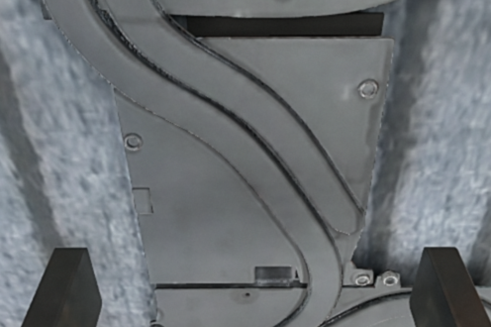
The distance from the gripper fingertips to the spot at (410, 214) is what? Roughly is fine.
Roughly 5 centimetres.

